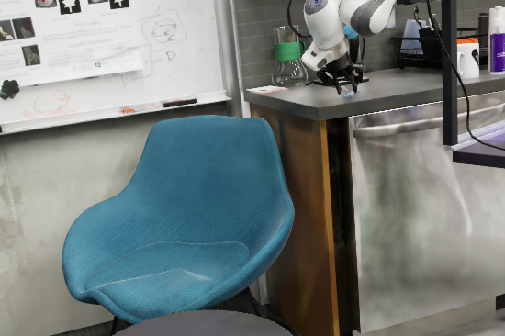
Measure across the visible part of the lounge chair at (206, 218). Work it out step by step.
Actual size ≈ 75.5 cm
Edges: (65, 237), (293, 207)
Apparent size = sqrt((293 - 65)^2 + (237 - 207)^2) = 230 px
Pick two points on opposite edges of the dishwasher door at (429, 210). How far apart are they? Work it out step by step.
Actual size ≈ 70.0 cm
Edges: (423, 103), (435, 312)
Apparent size = sqrt((435 - 423)^2 + (312 - 103)^2) = 209 px
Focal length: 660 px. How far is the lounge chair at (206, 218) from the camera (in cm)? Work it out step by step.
Depth = focal length * actual size / apparent size = 660 * 75.5 / 230 = 216.7 cm
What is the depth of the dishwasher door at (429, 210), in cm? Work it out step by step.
Depth = focal length * actual size / apparent size = 660 * 70.0 / 209 = 221.1 cm
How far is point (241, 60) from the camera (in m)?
2.42
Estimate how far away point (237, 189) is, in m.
2.33
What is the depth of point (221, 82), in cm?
256.9
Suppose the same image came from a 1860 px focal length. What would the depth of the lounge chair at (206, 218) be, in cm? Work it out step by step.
Depth = focal length * actual size / apparent size = 1860 * 75.5 / 230 = 610.6 cm
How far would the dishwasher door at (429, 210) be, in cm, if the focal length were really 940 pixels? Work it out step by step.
Depth = focal length * actual size / apparent size = 940 * 70.0 / 209 = 314.8 cm
